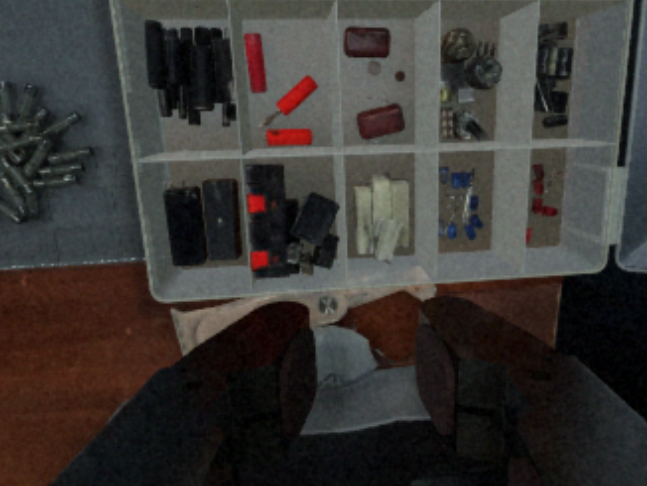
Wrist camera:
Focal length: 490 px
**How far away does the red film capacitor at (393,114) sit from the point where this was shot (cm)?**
Roughly 24.7 centimeters

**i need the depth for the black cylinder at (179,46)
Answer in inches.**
Roughly 9.0 inches

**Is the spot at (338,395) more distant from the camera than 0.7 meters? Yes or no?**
No

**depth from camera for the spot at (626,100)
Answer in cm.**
Roughly 87.9 centimeters

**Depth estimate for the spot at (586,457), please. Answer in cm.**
Roughly 9.3 centimeters

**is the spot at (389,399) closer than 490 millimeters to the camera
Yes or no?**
Yes

